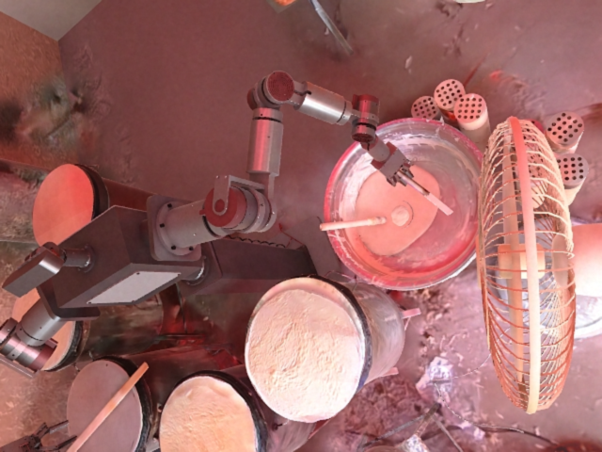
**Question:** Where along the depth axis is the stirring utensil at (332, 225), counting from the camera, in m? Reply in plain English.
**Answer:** In this image, the depth of the stirring utensil at (332, 225) is roughly 1.49 meters.

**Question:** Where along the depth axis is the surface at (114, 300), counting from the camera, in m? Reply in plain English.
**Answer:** In this image, the depth of the surface at (114, 300) is roughly 1.30 meters.

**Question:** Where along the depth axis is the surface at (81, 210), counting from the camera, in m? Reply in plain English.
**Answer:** In this image, the depth of the surface at (81, 210) is roughly 1.84 meters.

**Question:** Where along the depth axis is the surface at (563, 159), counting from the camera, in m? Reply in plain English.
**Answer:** In this image, the depth of the surface at (563, 159) is roughly 1.43 meters.

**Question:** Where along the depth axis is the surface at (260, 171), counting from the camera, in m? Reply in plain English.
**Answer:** In this image, the depth of the surface at (260, 171) is roughly 1.10 meters.

